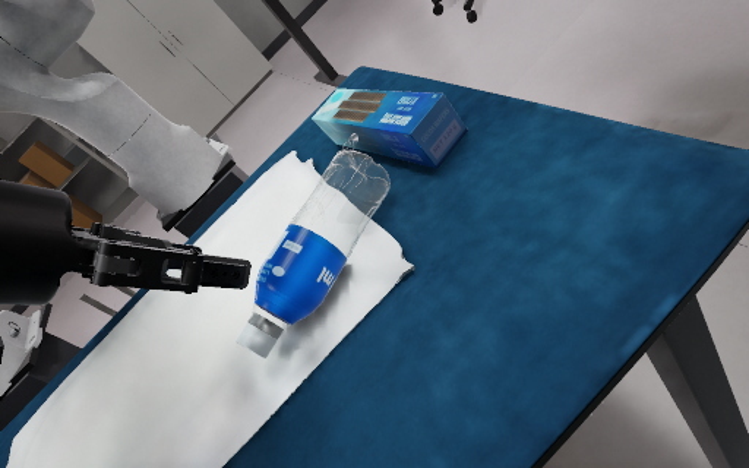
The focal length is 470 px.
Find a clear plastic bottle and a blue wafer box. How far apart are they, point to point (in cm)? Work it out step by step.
Clear plastic bottle: pixel (319, 231), depth ≈ 41.0 cm
Blue wafer box: pixel (403, 123), depth ≈ 44.5 cm
Gap across the image ≈ 12.6 cm
Depth gap = 44.5 - 41.0 = 3.5 cm
Straight-line distance = √(gap across the image² + depth gap²) = √(12.6² + 3.5²) = 13.1 cm
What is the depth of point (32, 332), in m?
0.903
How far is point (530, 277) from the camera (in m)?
0.318
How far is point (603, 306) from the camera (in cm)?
27.5
